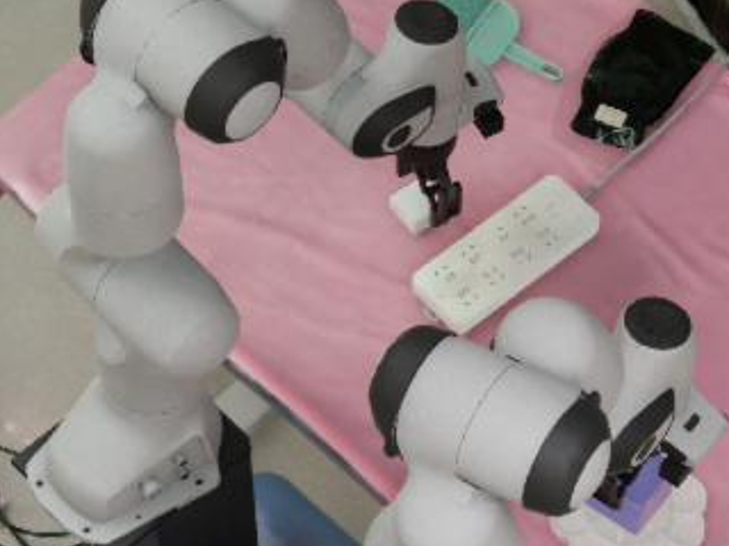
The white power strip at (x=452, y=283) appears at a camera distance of 3.17 m.
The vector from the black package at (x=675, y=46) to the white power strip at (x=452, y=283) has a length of 0.46 m.
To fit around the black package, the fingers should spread 0.13 m.
